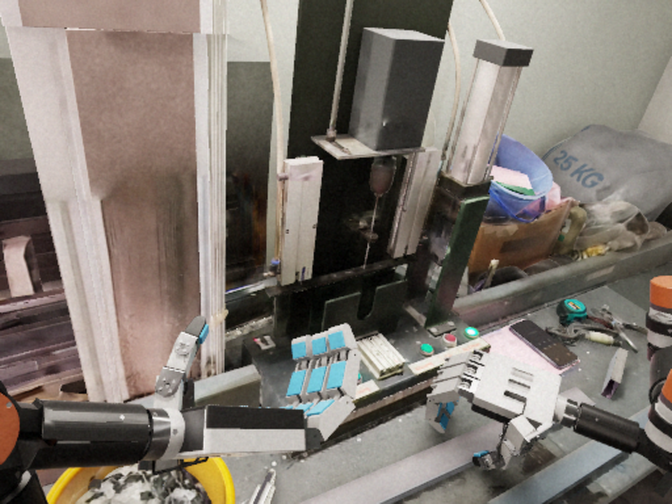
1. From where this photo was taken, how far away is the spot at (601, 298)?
The camera sees the spot at (601, 298) at a depth of 1334 millimeters.
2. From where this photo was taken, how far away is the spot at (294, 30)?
The camera sees the spot at (294, 30) at a depth of 979 millimeters.
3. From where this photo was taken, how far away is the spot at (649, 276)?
The camera sees the spot at (649, 276) at a depth of 1472 millimeters.
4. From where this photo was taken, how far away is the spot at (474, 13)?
The camera sees the spot at (474, 13) at a depth of 1187 millimeters.
